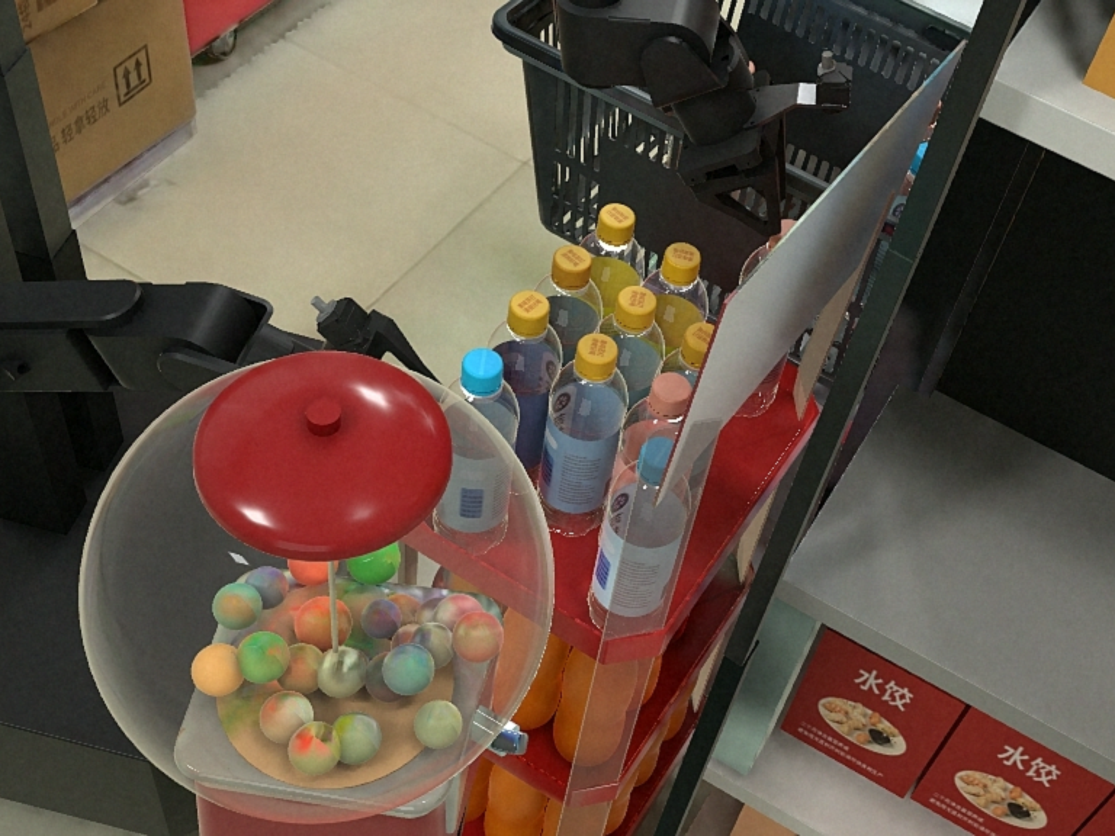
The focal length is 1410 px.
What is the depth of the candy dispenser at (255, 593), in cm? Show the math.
Actual size ≈ 23.1 cm
Opposite edges: (78, 593), (554, 593)
Size in pixels = 554 - 78 = 476 px
Distance = focal length * actual size / size in pixels = 1410 * 23.1 / 476 = 68.4 cm
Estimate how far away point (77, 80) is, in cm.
203.5
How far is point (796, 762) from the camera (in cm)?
132.6
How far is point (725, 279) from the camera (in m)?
1.322
